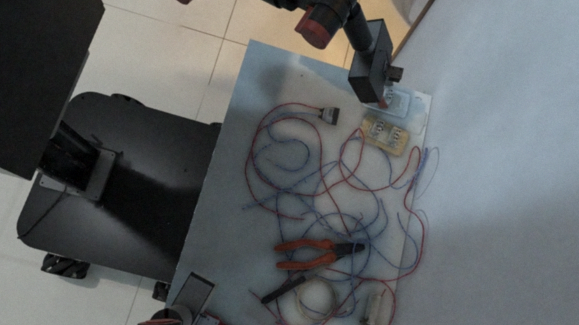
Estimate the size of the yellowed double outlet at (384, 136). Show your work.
Physical size ≈ 11.5 cm
Endpoints: (360, 124), (405, 146)
Apparent size = √((405 − 360)² + (146 − 124)²) = 50 px
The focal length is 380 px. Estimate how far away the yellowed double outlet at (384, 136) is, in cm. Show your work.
Depth = focal length × physical size ÷ apparent size = 380 × 11.5 ÷ 50 = 87.4 cm
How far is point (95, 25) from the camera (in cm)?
58.4
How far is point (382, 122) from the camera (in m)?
0.872
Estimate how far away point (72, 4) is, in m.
0.518
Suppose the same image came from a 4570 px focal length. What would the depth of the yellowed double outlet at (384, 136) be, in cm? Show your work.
Depth = focal length × physical size ÷ apparent size = 4570 × 11.5 ÷ 50 = 1051.1 cm
